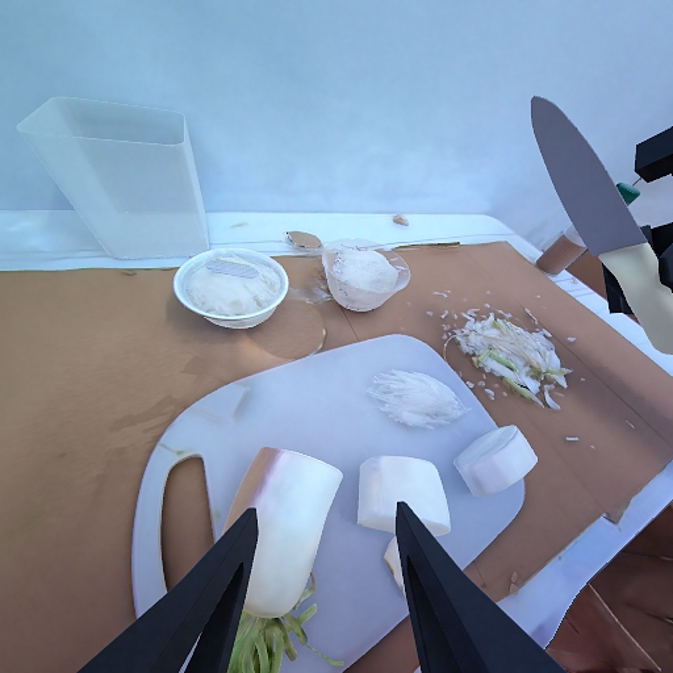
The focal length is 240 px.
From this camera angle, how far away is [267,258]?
0.299 m

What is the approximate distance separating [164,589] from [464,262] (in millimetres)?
575

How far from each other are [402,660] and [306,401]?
7.04 inches

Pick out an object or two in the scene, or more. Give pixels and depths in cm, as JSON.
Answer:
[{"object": "shredded food", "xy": [216, 299], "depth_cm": 23.9}, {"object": "knife", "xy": [568, 164], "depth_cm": 12.9}, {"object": "clear plastic bin", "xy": [133, 166], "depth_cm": 24.7}]

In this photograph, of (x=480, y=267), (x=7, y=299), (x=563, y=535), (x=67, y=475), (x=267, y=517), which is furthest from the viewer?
(x=480, y=267)

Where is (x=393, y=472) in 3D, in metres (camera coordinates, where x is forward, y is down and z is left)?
(0.170, 0.096, -0.040)

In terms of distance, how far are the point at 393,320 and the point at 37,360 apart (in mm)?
375

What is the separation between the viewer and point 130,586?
15.1 cm

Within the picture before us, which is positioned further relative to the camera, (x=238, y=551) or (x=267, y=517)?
(x=267, y=517)

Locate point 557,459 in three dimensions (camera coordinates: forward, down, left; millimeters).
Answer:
(258, 130, -235)

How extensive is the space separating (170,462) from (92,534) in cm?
5.5

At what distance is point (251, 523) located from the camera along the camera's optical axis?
8.7 centimetres

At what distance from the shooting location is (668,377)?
37.7 centimetres

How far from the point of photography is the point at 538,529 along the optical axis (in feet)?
0.699

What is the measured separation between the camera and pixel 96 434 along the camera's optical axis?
195mm

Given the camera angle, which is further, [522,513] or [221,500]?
[522,513]

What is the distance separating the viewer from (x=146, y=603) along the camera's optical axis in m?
0.144

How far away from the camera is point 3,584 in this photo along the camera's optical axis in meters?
0.142
